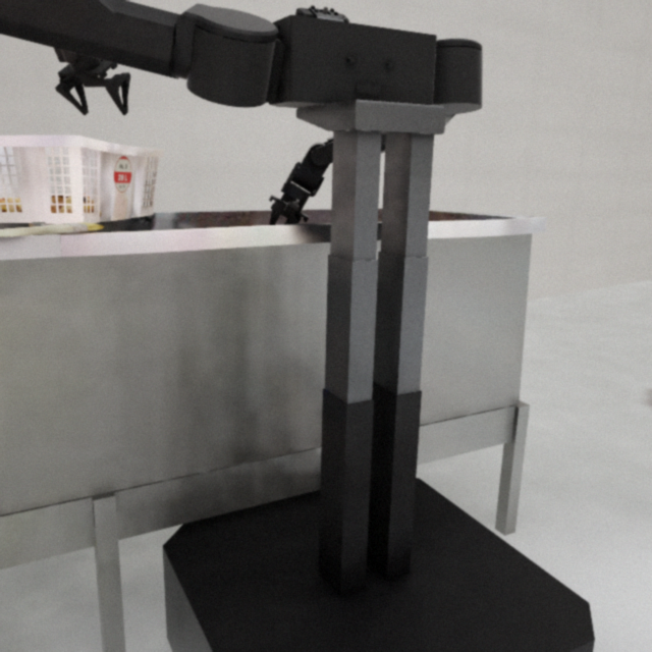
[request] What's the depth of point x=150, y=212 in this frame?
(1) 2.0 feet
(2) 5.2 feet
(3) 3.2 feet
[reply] (2)
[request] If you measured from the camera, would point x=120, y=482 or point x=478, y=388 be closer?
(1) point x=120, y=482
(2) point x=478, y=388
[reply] (1)
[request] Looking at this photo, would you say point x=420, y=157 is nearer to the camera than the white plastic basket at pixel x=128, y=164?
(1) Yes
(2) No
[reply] (1)
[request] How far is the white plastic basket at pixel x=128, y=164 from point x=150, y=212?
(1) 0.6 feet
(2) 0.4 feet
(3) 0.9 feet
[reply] (1)
